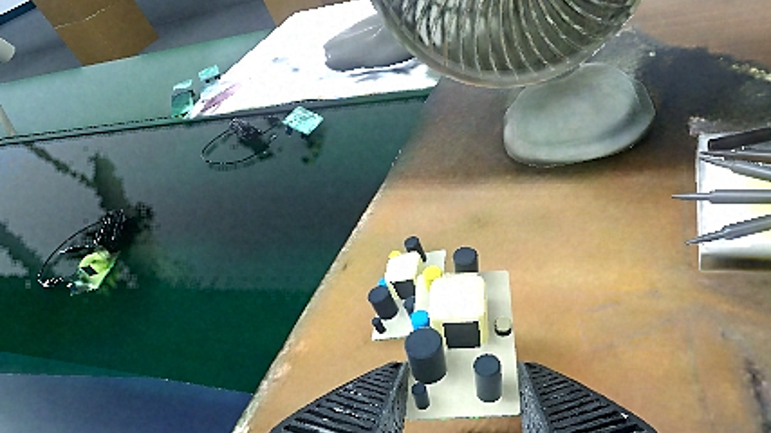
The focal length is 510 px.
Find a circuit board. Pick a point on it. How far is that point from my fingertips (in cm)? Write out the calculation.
Where the fingertips would meet: at (463, 369), depth ≈ 16.6 cm
Circuit board: at (454, 367), depth ≈ 16.1 cm
Ahead = object depth − fingertip depth = 16.1 − 16.6 = -0.5 cm
Right of the fingertips ≈ -0.3 cm
Down from the fingertips ≈ -0.2 cm
Total distance = √(ahead² + right² + down²) = √((-0.5)² + (-0.3)² + (-0.2)²) = 0.6 cm
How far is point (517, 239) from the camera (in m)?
0.278
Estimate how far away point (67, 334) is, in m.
0.496
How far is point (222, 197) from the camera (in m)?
0.607
